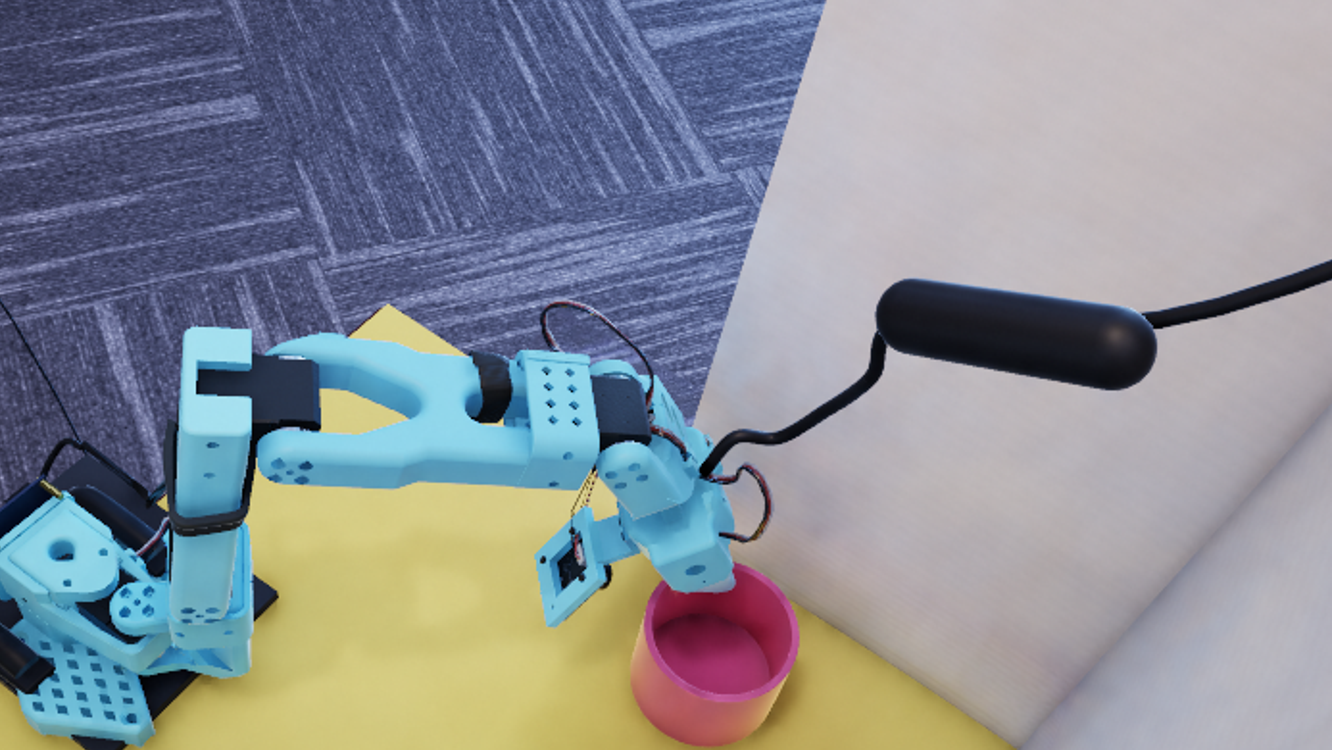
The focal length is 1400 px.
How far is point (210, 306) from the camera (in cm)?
175.0
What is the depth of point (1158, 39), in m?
0.46
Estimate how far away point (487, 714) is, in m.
0.72
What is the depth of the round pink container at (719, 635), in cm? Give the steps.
True size: about 9.7 cm
Edge pixels: (669, 736), (752, 569)
Size in pixels = sqrt((752 - 669)^2 + (736 - 569)^2) = 186 px
Depth = focal length * true size / size in pixels = 1400 * 9.7 / 186 = 73.0 cm
